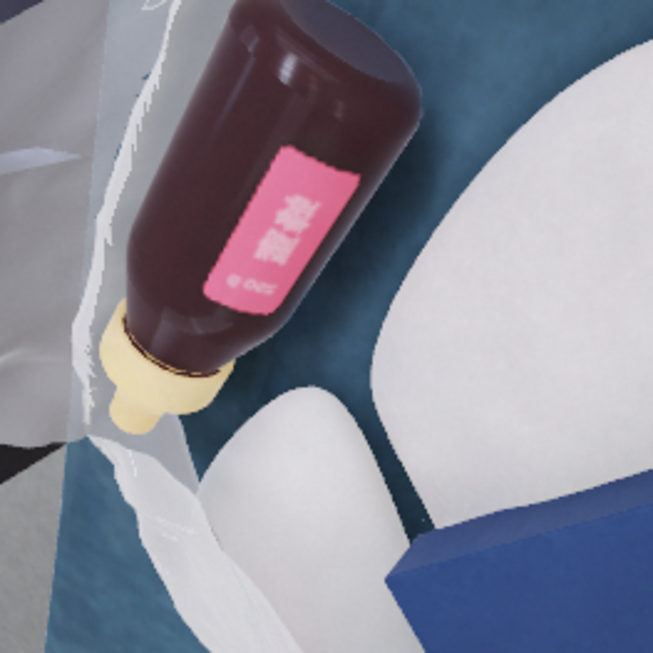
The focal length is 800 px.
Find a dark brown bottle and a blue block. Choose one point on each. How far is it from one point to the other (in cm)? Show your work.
Dark brown bottle: at (331, 98), depth ≈ 18.6 cm
Blue block: at (649, 599), depth ≈ 18.8 cm
Gap across the image ≈ 13.9 cm
Depth gap = 18.8 - 18.6 = 0.2 cm
Straight-line distance = √(gap across the image² + depth gap²) = √(13.9² + 0.2²) = 13.9 cm
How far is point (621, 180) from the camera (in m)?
0.18
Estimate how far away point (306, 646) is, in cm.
27.3
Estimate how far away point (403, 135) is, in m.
0.20
